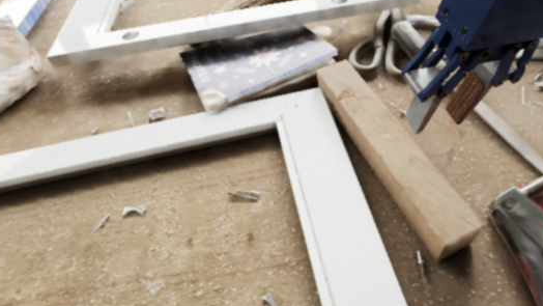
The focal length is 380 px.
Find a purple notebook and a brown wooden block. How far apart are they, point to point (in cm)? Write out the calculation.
Purple notebook: pixel (279, 63), depth ≈ 56.1 cm
Brown wooden block: pixel (413, 171), depth ≈ 40.6 cm
Gap in the image plane ≈ 20.7 cm
Depth gap = 56.1 − 40.6 = 15.5 cm
Total distance = √(gap in the image plane² + depth gap²) = √(20.7² + 15.5²) = 25.9 cm
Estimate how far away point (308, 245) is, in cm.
38.9
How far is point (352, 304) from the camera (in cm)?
34.7
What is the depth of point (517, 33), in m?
0.259
